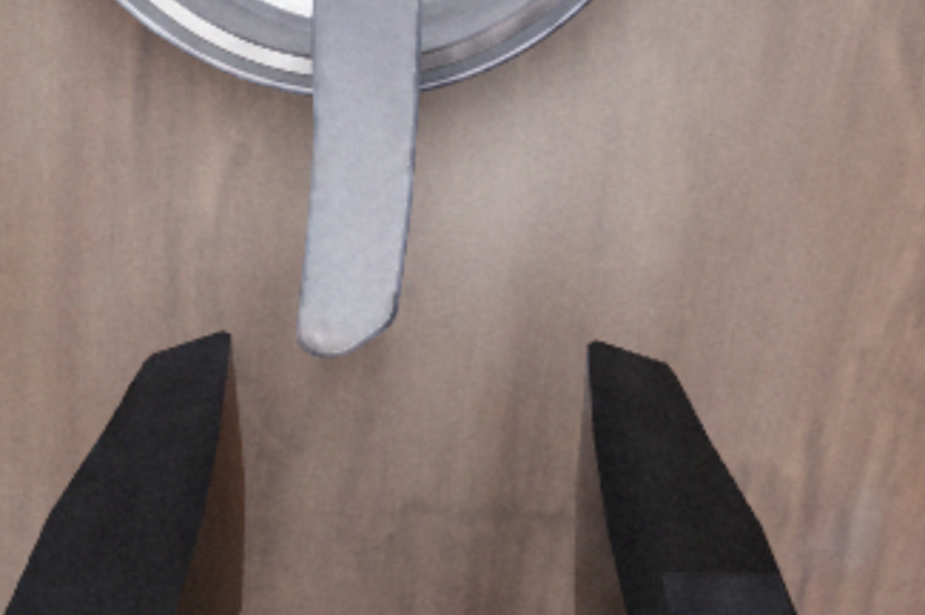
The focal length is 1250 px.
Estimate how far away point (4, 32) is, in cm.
21.4
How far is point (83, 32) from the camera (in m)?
0.214
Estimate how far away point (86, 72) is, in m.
0.216
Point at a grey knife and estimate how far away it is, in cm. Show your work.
Location: (348, 240)
Endpoints: (313, 104), (418, 109)
Apparent span = √((418 − 313)² + (109 − 104)²) = 105 px
Physical span ≈ 1.5 cm
Depth = focal length × physical span / apparent span = 1250 × 1.5 / 105 = 17.9 cm
